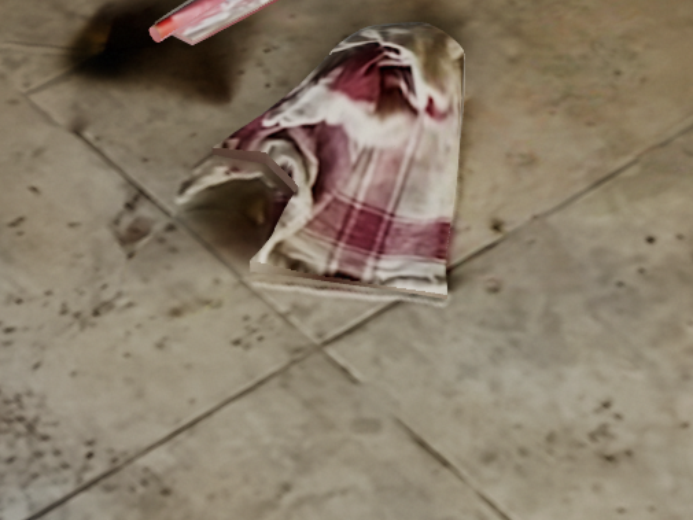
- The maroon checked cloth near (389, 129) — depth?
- About 2.4 meters
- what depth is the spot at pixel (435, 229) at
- About 2.4 meters
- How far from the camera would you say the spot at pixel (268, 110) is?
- About 2.5 meters
